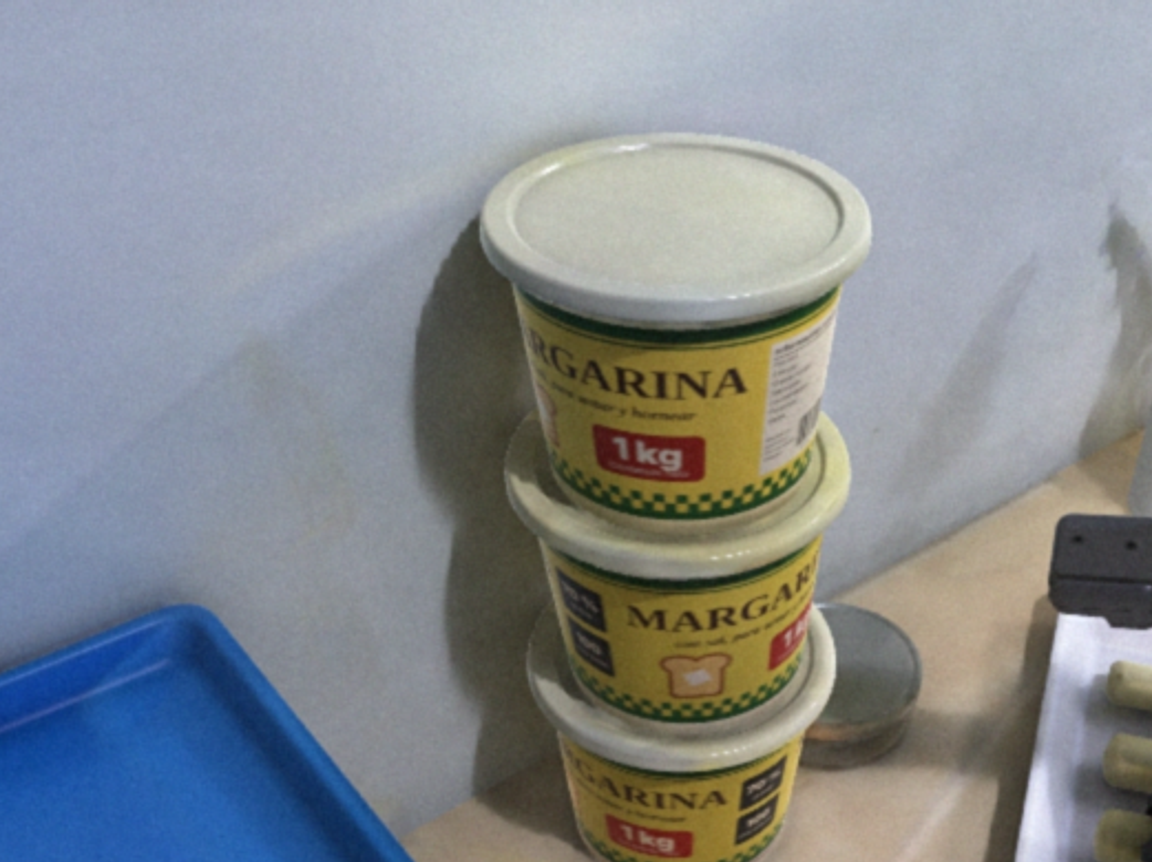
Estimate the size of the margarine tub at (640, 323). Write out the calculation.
Actual size ≈ 16.1 cm
Edge pixels: (675, 132), (675, 534)
Size in pixels = 534 - 132 = 402 px
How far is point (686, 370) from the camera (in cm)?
46.7
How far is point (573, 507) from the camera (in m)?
0.535
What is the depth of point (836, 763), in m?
0.715
